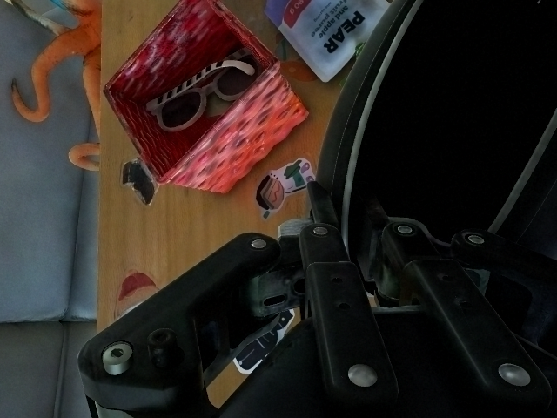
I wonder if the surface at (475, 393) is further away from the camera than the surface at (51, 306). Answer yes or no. No.
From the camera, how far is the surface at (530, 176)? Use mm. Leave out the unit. 124
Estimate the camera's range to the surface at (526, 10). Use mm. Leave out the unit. 180
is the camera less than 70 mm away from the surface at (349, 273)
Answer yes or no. No.
